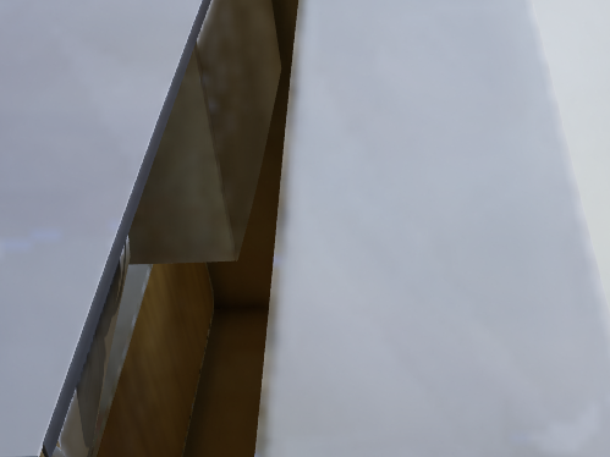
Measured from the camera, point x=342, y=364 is 12.3 cm away.
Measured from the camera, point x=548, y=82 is 17.7 cm away.
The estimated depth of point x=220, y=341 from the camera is 59.8 cm.
